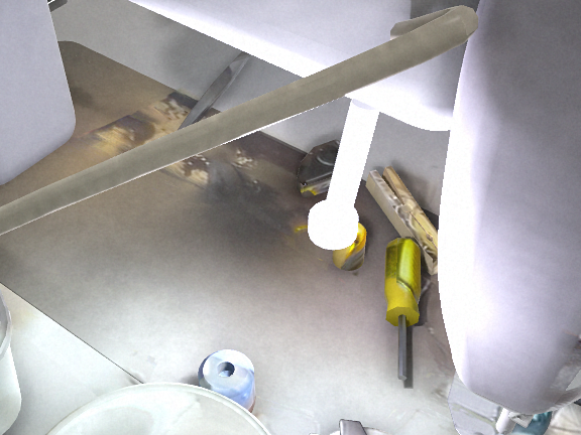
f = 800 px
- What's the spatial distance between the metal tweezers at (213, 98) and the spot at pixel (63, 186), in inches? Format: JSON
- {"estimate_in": 12.0}
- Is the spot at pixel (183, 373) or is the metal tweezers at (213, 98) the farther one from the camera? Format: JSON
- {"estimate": "metal tweezers at (213, 98)"}
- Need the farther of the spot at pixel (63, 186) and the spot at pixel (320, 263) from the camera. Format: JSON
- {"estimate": "spot at pixel (320, 263)"}
